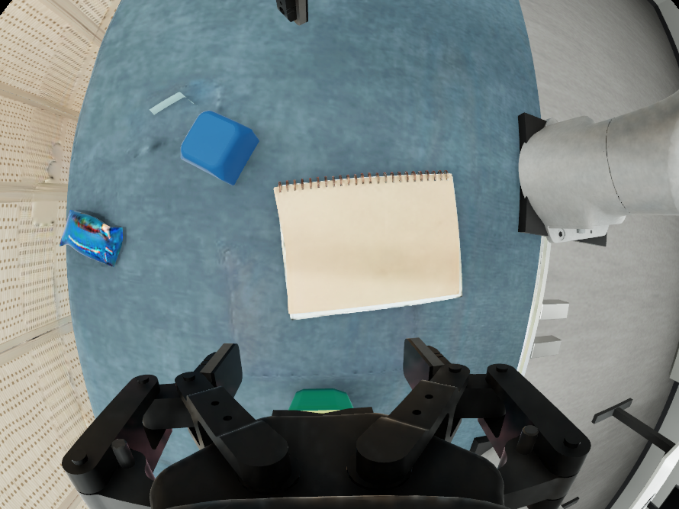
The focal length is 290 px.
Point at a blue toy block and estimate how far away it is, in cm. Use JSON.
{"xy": [211, 149], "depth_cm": 25.1}
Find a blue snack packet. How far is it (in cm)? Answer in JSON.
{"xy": [98, 236], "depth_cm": 28.0}
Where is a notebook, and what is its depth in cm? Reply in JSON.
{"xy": [364, 234], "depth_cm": 32.2}
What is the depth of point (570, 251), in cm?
115.6
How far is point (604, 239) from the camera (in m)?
0.342
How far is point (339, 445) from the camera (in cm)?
6.4
